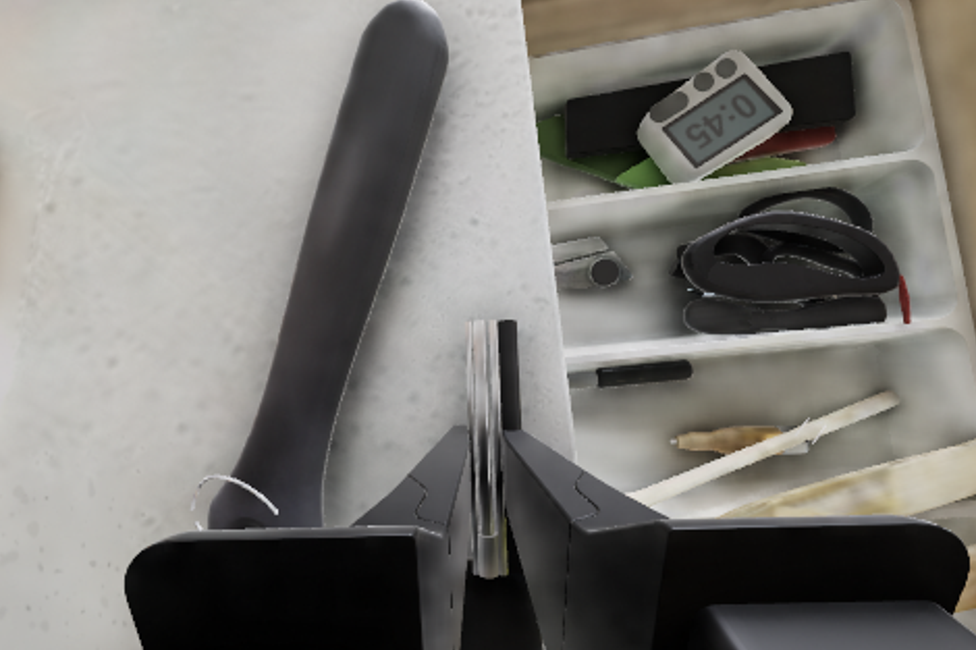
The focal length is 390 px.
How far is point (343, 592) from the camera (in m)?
0.038
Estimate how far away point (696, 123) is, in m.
0.237
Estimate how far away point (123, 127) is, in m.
0.143
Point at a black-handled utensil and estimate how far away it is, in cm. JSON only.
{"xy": [414, 42], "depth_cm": 11.4}
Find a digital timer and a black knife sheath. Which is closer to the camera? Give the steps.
Digital timer: pixel (715, 127), depth: about 23.6 cm
Black knife sheath: pixel (613, 115), depth: about 26.1 cm
Depths: 23.6 < 26.1
Closer: digital timer
